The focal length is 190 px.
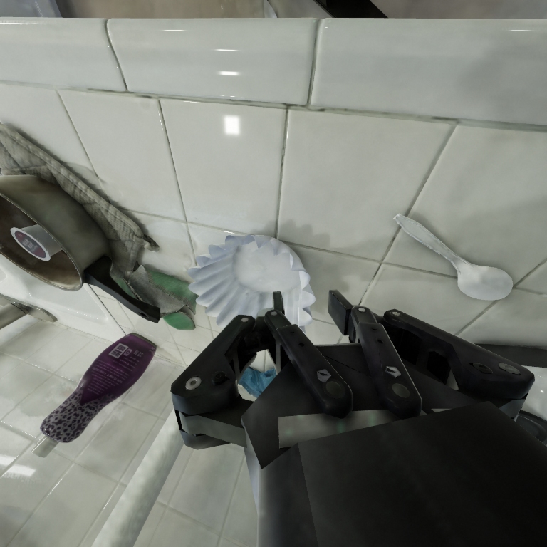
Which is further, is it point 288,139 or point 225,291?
point 225,291

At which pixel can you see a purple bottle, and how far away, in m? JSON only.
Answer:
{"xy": [129, 362], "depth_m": 0.445}

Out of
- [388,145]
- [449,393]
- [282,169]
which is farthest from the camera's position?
[282,169]

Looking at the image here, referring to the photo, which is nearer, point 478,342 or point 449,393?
point 449,393

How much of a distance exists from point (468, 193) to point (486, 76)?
0.217 ft

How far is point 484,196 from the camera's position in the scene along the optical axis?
0.140 meters

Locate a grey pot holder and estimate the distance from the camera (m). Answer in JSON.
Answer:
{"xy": [21, 153], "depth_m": 0.221}

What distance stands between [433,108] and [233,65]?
0.447ft

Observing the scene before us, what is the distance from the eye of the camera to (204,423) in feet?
0.225

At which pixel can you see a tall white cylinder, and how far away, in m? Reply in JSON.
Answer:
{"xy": [117, 527], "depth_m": 0.275}

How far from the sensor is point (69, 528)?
0.334m

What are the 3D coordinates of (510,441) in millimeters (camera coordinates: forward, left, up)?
(32, -39, -28)

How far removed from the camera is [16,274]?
1.857ft

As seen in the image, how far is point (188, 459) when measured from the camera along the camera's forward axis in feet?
1.347

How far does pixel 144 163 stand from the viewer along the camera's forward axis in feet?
0.653

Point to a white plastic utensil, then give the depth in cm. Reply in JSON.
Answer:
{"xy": [469, 280], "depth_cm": 16.7}

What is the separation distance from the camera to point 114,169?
0.214m

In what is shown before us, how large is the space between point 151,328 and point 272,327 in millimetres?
455

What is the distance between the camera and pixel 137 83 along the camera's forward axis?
0.517 feet

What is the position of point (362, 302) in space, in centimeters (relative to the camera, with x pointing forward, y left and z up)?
(23.0, -10.7, -3.5)

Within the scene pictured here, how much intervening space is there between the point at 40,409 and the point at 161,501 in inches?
14.70
